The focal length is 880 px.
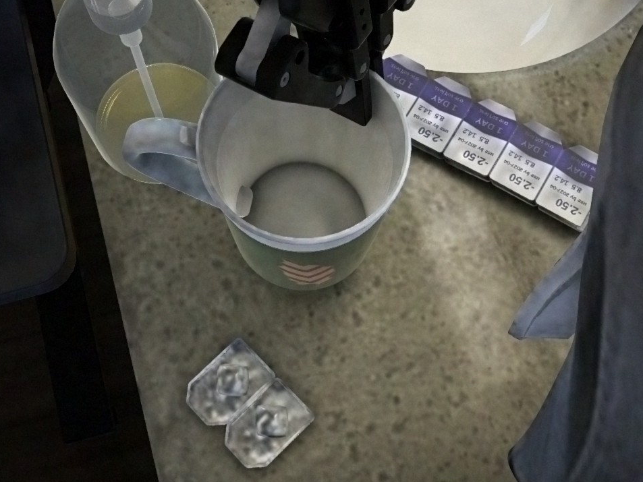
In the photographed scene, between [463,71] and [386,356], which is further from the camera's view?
[463,71]

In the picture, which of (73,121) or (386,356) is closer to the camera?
(386,356)

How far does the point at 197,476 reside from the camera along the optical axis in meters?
0.462

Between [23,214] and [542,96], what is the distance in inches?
12.36

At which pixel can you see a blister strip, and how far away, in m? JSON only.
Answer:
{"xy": [539, 160], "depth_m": 0.501}

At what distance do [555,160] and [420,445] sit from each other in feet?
0.582

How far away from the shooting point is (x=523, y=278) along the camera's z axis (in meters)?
0.496

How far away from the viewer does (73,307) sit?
125.4cm

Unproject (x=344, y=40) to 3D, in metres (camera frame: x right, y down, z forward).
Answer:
(0.009, -0.078, 0.344)

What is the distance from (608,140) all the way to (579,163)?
0.356m

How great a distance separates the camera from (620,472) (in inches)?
8.01

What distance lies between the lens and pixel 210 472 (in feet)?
1.517

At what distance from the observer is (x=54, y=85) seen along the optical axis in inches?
57.50

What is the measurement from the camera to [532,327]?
270 mm

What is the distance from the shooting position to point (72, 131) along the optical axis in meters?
1.437

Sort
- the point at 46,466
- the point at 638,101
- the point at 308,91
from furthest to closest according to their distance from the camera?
the point at 46,466, the point at 308,91, the point at 638,101

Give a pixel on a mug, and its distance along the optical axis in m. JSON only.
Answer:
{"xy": [332, 168], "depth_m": 0.480}

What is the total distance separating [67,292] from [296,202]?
864mm

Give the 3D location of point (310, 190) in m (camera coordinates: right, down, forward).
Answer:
(-0.006, -0.027, 0.478)
